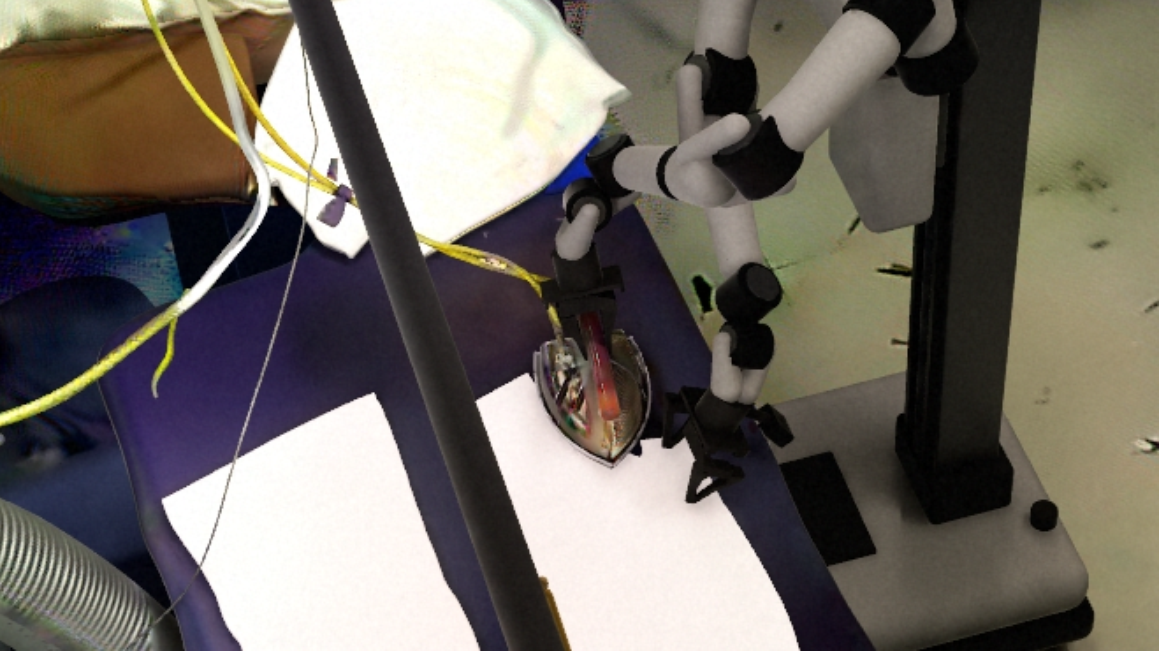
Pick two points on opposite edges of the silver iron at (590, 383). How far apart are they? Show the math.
Actual size ≈ 17.4 cm
Endpoints: (540, 348), (647, 423)
Apparent size = √((647 − 540)² + (423 − 348)²) = 131 px
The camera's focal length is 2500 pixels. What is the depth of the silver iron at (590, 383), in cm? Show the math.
Depth = focal length × actual size ÷ apparent size = 2500 × 17.4 ÷ 131 = 332.1 cm
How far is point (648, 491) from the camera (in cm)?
308.2
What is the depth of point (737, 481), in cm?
302.4
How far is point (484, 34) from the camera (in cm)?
355.8
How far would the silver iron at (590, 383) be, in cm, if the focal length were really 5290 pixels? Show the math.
Depth = focal length × actual size ÷ apparent size = 5290 × 17.4 ÷ 131 = 702.6 cm
